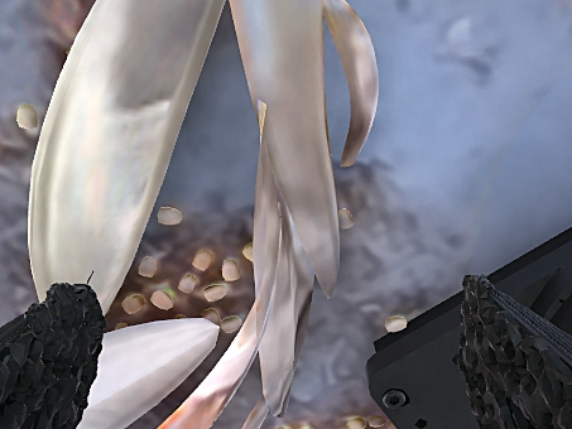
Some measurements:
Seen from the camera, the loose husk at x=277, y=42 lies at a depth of 129 mm.
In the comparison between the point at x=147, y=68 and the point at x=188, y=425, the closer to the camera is the point at x=147, y=68.
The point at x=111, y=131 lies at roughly 144 mm from the camera.
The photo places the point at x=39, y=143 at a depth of 155 mm.
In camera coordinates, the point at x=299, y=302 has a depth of 209 mm.
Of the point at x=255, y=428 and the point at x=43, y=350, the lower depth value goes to the point at x=43, y=350.
